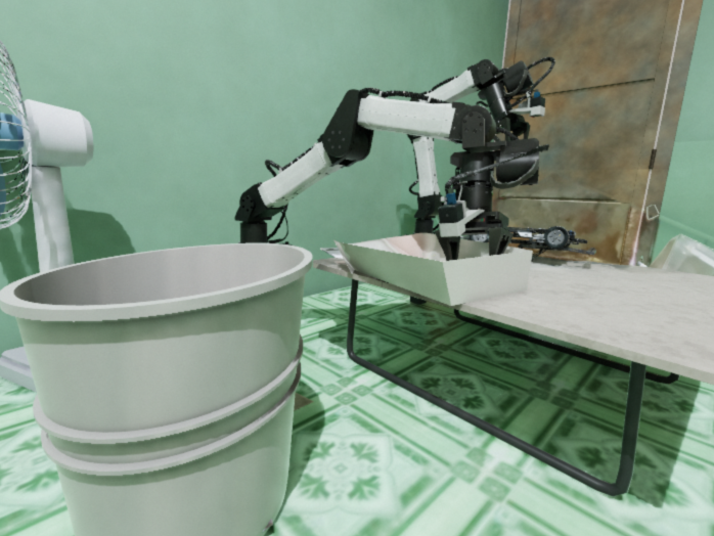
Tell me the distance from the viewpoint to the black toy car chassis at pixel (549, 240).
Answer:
33.9 in
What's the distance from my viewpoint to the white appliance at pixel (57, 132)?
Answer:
25.4 in
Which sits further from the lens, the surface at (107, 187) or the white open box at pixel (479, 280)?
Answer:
the surface at (107, 187)
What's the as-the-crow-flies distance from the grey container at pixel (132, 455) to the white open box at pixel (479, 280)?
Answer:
18.5 in
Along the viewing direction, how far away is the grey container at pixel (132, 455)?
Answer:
12.3 in
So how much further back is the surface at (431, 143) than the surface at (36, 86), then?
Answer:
17.0 in
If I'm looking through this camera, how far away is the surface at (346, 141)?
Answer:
27.0 in
